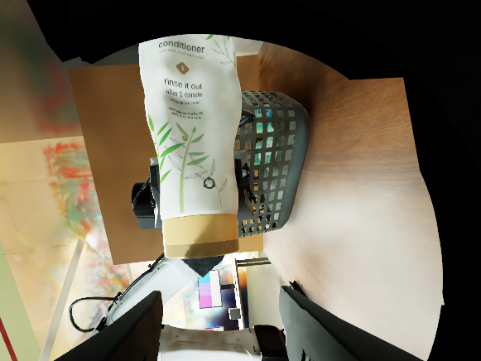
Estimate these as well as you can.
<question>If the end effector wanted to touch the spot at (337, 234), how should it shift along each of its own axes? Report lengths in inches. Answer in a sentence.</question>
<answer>In the end effector's own frame, reaching the spot at (337, 234) takes a move of 9.1 in right, 3.4 in down and 10.0 in forward.</answer>
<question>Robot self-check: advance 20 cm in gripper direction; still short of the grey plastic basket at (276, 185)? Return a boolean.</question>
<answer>true</answer>
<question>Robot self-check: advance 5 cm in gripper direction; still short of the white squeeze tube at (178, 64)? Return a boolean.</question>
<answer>true</answer>
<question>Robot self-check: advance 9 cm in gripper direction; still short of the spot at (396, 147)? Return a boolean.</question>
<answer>true</answer>
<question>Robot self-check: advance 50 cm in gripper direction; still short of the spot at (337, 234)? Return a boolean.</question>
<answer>false</answer>
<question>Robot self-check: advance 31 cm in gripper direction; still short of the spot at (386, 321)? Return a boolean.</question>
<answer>false</answer>
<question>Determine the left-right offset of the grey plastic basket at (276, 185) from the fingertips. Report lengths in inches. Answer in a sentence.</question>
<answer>The lateral shift required before the jaws line up with the grey plastic basket at (276, 185) is 6.1 in right.</answer>
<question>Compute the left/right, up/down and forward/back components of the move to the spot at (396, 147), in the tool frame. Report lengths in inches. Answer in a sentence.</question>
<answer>In the end effector's own frame, reaching the spot at (396, 147) takes a move of 8.7 in right, 2.7 in up and 6.7 in forward.</answer>
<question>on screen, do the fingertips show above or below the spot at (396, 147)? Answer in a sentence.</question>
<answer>In the camera image, the fingertips are below the spot at (396, 147).</answer>
